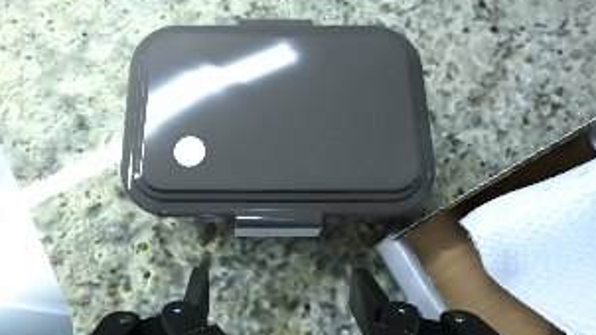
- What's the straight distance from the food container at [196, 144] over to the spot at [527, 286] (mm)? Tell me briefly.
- roughly 230 mm
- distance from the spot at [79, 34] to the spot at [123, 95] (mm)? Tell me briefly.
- Best guess: 69 mm.
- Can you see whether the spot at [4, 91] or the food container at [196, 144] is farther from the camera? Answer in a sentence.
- The spot at [4, 91] is deeper.
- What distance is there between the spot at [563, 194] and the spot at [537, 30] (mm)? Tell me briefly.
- Looks like 168 mm.
